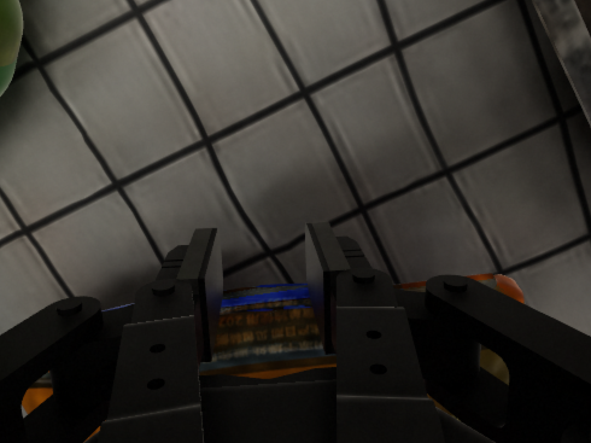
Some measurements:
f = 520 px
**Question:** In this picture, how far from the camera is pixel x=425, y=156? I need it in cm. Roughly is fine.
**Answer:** Its depth is about 18 cm.

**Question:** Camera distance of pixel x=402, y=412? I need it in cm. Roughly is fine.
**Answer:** Looks like 7 cm.

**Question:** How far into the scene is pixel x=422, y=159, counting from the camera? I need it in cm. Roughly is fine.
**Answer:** The depth is 18 cm.

